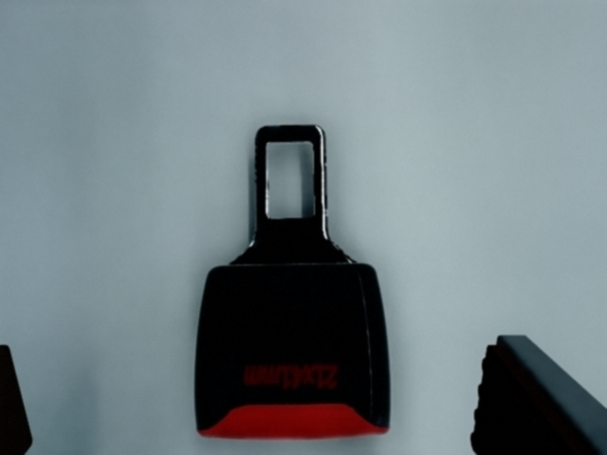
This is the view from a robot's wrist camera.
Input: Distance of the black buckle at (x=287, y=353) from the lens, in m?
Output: 0.096 m
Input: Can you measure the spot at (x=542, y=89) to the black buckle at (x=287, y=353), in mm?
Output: 120 mm
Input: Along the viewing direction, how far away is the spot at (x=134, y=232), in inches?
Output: 5.1 in
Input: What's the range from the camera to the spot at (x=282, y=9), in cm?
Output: 13.9 cm
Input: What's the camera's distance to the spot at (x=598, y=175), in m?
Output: 0.131 m
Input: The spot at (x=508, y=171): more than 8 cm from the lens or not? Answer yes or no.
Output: yes
